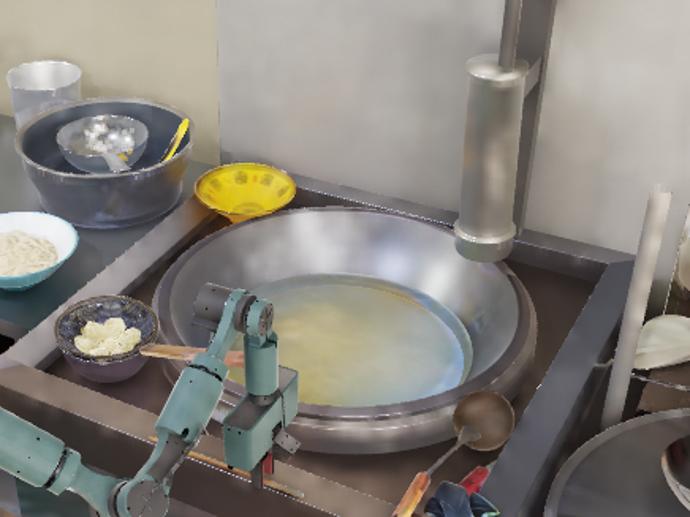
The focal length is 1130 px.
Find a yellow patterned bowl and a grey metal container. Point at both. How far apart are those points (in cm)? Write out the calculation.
Yellow patterned bowl: at (266, 187), depth ≈ 244.7 cm
Grey metal container: at (40, 81), depth ≈ 267.0 cm
Offset across the image ≈ 59.4 cm
Depth offset = 267.0 - 244.7 = 22.3 cm
Straight-line distance = √(offset across the image² + depth offset²) = √(59.4² + 22.3²) = 63.4 cm
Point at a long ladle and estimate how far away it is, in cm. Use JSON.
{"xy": [472, 418], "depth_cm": 183.8}
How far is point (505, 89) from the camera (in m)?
1.913
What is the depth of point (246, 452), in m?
1.547
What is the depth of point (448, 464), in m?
1.807
